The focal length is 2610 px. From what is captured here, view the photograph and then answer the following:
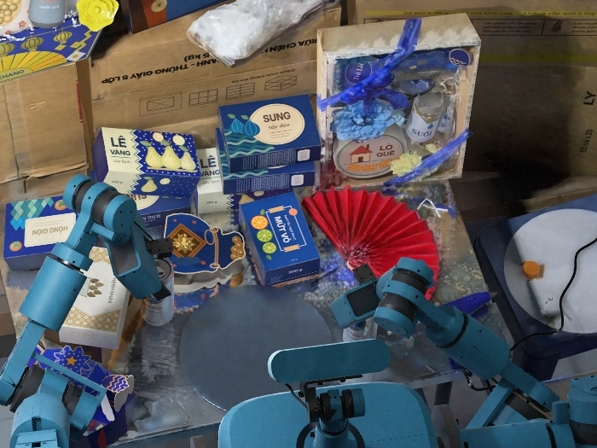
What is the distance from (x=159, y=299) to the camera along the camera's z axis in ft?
13.54

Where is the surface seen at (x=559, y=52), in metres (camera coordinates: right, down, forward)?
(0.436, -0.286, 4.364)

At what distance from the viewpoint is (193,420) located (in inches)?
163.12

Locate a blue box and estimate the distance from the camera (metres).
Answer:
[283, 239], 4.281 metres

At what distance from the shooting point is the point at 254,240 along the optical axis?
427.7 cm

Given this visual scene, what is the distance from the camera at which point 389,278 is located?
3.88 meters

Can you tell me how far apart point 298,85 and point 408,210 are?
280 mm

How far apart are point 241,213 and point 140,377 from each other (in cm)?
33.5

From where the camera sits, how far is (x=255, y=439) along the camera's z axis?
11.375 ft

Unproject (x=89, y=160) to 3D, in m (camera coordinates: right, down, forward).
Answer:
(-0.353, -0.108, 4.416)

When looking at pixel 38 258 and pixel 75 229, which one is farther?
pixel 38 258

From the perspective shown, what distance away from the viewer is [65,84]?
4.11 metres

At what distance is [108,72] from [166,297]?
37.1 cm

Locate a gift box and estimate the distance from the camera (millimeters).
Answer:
(381, 121), 4263 millimeters

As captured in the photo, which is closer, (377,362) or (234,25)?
(377,362)

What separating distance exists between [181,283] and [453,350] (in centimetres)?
60.7

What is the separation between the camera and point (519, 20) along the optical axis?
168.86 inches

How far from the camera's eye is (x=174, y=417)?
414.5 centimetres

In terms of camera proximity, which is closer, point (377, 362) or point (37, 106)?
point (377, 362)
